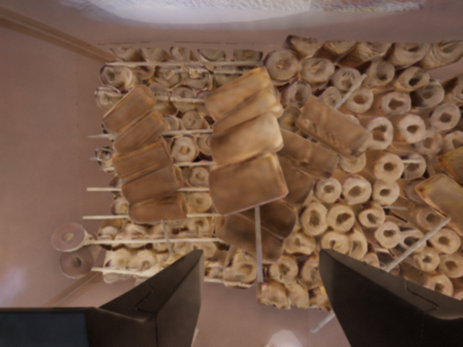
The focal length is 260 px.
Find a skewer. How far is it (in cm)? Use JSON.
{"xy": [139, 122], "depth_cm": 17.5}
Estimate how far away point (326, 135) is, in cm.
14.4
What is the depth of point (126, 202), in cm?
20.7
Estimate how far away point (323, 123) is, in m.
0.142
